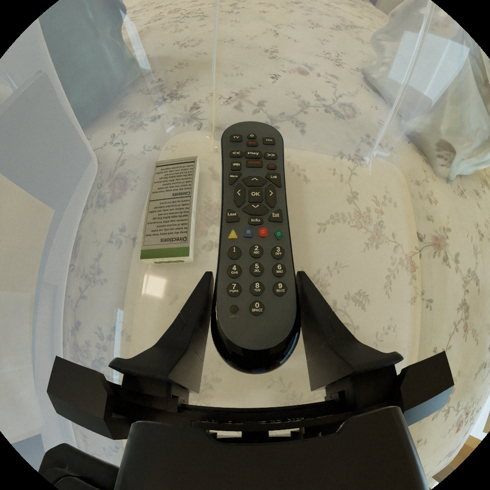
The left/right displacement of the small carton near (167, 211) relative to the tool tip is 7.3 cm left.
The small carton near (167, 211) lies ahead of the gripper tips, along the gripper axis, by 6.8 cm.
